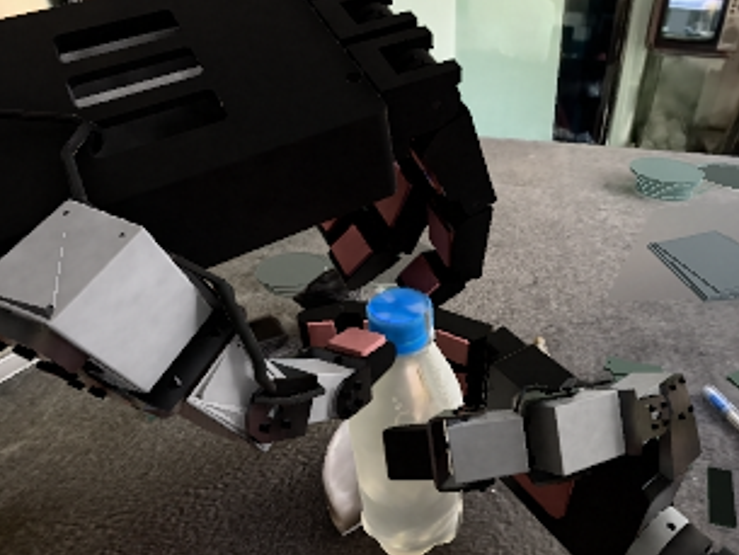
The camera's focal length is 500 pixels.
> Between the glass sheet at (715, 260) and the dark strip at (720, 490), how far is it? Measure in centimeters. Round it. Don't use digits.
Forty-six centimetres
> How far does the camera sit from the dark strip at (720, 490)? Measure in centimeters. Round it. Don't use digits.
Thirty-nine centimetres
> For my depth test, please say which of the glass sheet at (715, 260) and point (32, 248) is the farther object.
The glass sheet at (715, 260)
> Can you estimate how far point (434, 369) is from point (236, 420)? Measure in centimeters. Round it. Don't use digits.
Thirteen centimetres
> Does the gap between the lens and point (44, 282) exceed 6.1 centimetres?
Yes
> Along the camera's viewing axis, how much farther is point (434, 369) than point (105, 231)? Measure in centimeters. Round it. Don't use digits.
Thirteen centimetres
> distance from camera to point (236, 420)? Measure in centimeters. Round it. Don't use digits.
Seventeen centimetres
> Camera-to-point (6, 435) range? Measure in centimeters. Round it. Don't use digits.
Fifty-nine centimetres
